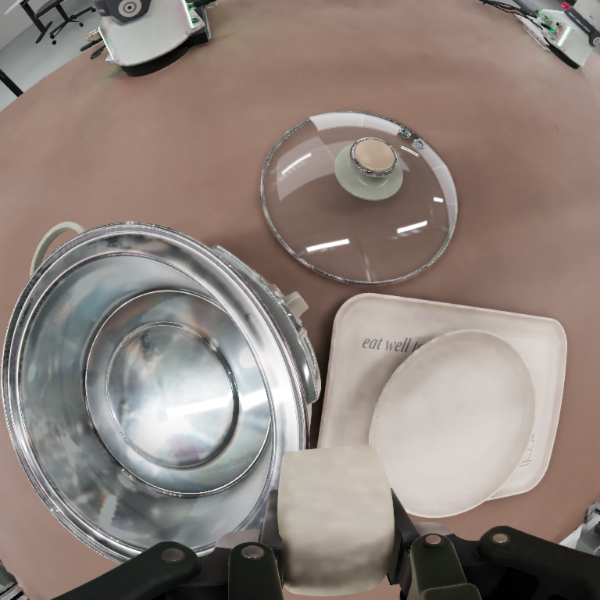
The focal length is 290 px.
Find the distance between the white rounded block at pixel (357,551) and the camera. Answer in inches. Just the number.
2.4

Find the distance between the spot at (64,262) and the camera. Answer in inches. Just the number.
6.2

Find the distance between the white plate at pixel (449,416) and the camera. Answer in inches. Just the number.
10.2

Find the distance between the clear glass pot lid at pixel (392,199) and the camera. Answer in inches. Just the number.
10.5

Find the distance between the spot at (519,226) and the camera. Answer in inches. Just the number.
11.7

